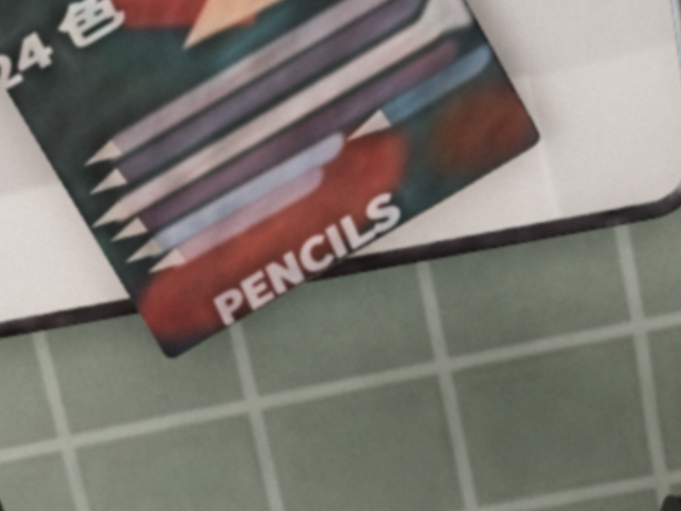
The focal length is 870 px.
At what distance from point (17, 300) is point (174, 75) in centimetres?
6.7

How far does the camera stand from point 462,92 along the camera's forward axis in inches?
6.98

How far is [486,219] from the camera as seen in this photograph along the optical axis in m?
0.196

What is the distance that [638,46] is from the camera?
189 millimetres

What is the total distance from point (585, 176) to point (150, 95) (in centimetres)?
9.6

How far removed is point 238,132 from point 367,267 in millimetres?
43

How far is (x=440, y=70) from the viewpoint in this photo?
0.177 metres

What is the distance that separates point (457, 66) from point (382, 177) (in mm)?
28

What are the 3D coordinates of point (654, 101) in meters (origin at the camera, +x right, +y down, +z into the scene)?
(0.070, -0.034, 0.190)

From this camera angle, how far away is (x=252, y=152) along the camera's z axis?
18.1 cm

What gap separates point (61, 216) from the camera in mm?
200

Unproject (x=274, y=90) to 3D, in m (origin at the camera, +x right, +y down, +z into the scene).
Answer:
(-0.014, -0.034, 0.179)

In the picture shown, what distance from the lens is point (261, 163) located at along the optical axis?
7.14 inches

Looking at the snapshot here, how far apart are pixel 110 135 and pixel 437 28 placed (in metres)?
0.071

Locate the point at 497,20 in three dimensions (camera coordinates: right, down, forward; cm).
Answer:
(3.5, -5.2, 18.9)

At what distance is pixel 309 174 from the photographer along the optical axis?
181mm

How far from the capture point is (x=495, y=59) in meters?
0.176
